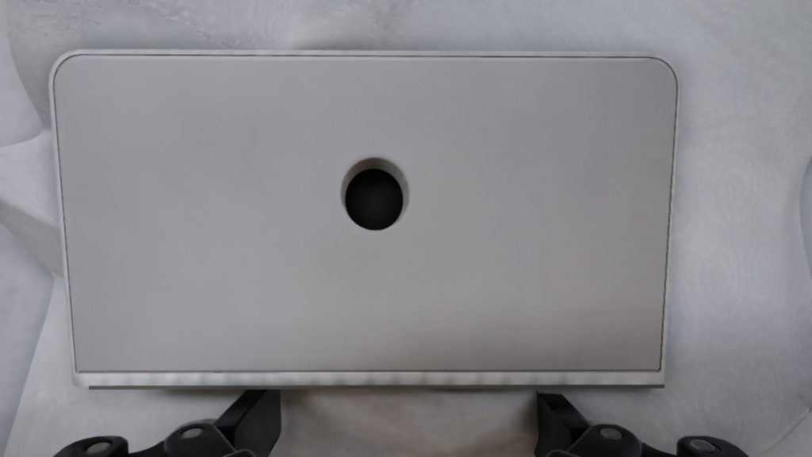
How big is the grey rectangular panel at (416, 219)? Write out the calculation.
Actual span ≈ 17.6 cm
Edge pixels: (59, 219), (673, 219)
Apparent span = 673 − 59 = 614 px
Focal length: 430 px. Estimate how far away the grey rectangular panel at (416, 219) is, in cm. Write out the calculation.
Distance from the camera = focal length × actual span ÷ apparent span = 430 × 17.6 ÷ 614 = 12.3 cm
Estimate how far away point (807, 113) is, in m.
0.136
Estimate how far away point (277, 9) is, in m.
0.125
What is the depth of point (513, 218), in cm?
12.3
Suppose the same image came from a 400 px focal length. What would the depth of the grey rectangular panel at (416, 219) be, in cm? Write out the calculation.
Distance from the camera = focal length × actual span ÷ apparent span = 400 × 17.6 ÷ 614 = 11.5 cm
